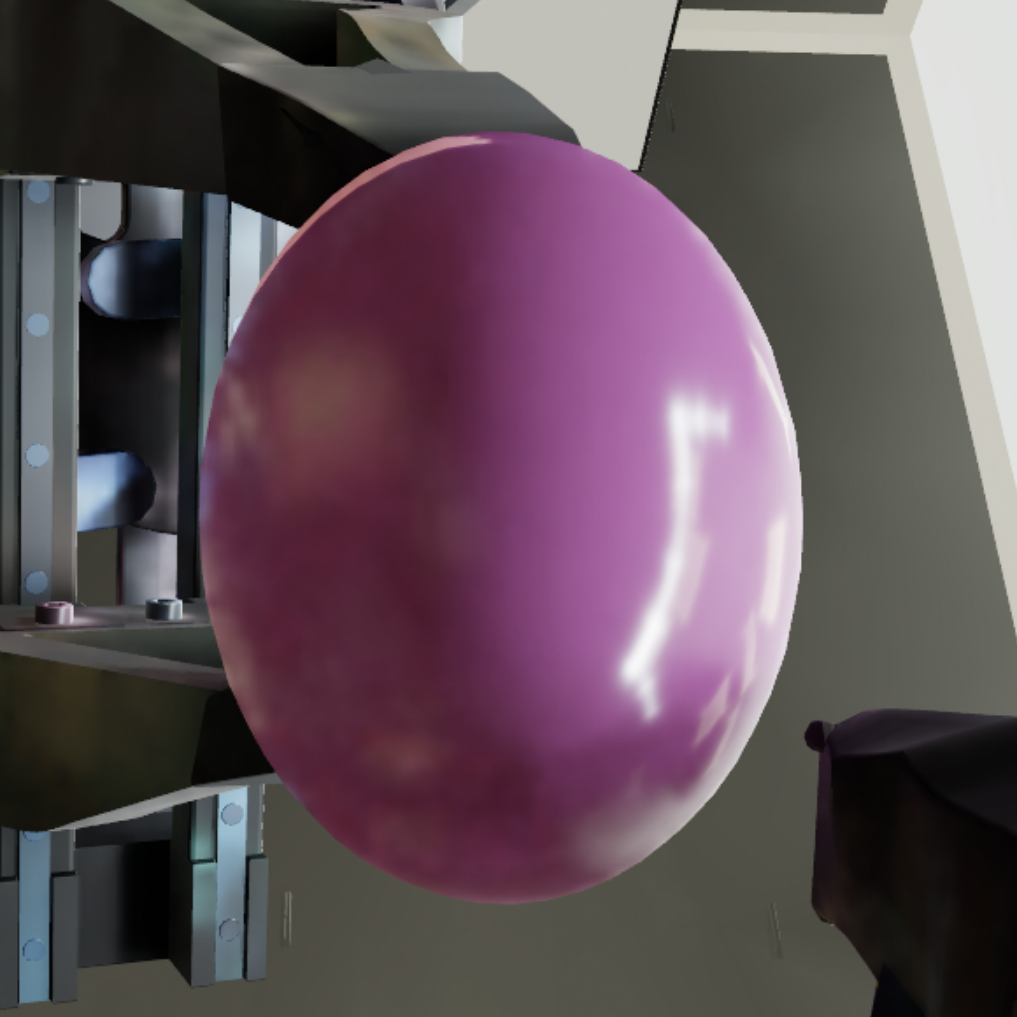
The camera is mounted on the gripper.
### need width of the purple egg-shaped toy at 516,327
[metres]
0.038

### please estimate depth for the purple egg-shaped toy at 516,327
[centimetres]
11.1

